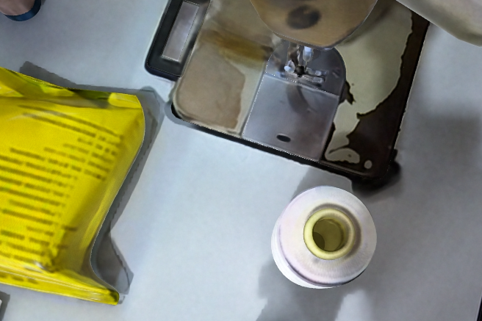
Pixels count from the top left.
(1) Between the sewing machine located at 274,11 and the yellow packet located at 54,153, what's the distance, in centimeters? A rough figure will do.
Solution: Roughly 16cm.
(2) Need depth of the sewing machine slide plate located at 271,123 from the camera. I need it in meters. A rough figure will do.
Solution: Roughly 0.30m.
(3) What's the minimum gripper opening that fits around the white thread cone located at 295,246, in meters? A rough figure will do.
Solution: Roughly 0.05m.
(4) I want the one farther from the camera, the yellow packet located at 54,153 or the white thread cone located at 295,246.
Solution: The yellow packet.
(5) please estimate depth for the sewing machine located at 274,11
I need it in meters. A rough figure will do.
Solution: Roughly 0.20m.
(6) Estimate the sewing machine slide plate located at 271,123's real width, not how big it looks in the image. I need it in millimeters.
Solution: Roughly 63mm.
